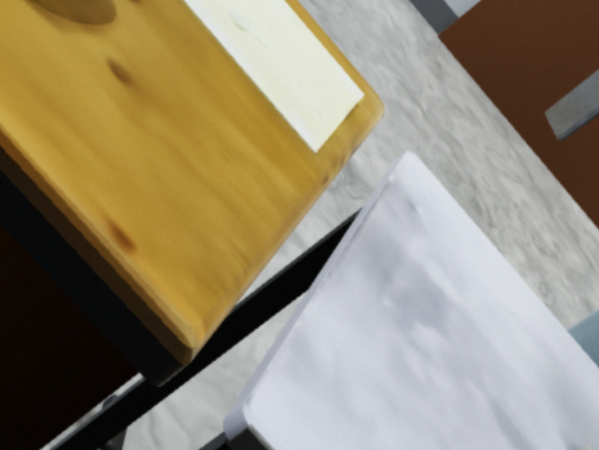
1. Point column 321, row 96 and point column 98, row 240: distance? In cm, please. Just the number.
37.9
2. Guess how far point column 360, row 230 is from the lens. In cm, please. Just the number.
99.7
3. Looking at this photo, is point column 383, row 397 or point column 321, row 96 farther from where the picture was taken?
point column 321, row 96
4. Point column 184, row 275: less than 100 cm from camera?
yes
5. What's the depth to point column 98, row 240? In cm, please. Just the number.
72.4
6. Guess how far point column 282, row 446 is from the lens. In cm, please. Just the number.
75.4
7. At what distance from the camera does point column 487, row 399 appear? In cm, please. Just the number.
99.0
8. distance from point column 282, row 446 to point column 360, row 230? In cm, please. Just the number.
28.1
